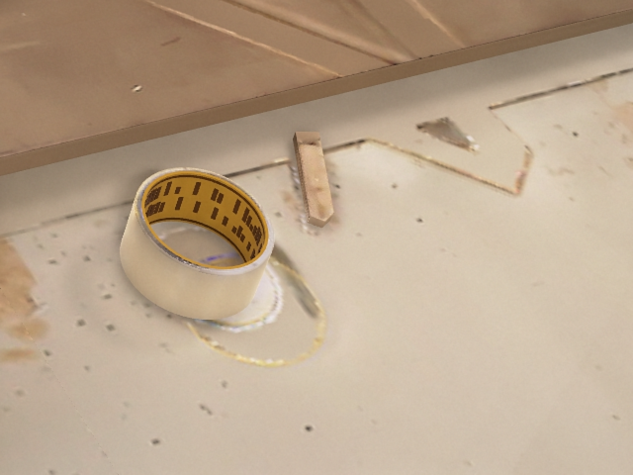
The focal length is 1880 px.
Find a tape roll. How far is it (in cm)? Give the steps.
Location: (153, 277)
Endpoints: (127, 220), (265, 266)
Size in pixels = sqrt((265 - 127)^2 + (266 - 220)^2) = 145 px
True size: about 8.8 cm
Distance from the camera = focal length * true size / size in pixels = 1880 * 8.8 / 145 = 114.1 cm
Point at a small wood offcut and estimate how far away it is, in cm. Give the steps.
Location: (316, 192)
Endpoints: (299, 181), (327, 176)
Size in pixels = sqrt((327 - 299)^2 + (181 - 176)^2) = 28 px
True size: about 1.9 cm
Distance from the camera = focal length * true size / size in pixels = 1880 * 1.9 / 28 = 127.6 cm
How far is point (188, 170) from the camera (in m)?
1.17
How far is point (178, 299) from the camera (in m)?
1.12
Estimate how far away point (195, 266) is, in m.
1.11
